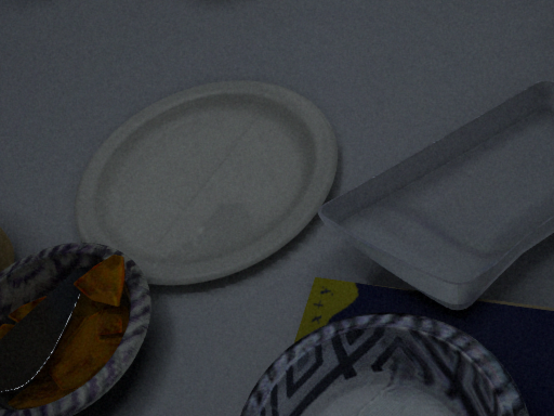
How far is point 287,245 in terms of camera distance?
60.0 cm

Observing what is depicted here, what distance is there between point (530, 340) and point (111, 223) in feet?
1.152

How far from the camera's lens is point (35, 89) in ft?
2.643

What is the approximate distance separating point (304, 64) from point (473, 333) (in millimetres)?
350

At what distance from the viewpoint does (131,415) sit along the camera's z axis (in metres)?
0.537

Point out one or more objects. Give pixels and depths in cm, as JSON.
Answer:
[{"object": "plastic tray", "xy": [430, 197], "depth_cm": 55.3}, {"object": "white oval plate", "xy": [199, 173], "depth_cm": 67.0}, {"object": "dark serving utensil", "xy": [11, 359], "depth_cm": 55.3}]

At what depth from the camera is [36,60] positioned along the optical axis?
2.752 feet

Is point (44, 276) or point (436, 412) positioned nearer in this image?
point (436, 412)

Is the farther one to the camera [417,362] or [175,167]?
[175,167]

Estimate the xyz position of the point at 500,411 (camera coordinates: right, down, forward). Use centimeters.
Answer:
(11.1, 10.1, 39.2)

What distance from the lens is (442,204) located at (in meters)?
0.546

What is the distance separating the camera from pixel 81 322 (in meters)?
0.584

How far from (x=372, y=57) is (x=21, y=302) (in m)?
0.364

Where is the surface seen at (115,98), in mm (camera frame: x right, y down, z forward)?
(-154, -105, 766)

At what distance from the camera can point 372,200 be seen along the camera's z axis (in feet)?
1.802

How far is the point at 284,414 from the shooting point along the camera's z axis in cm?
43.9

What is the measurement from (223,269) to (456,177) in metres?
0.181

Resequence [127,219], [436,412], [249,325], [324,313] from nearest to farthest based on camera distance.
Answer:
[436,412]
[324,313]
[249,325]
[127,219]
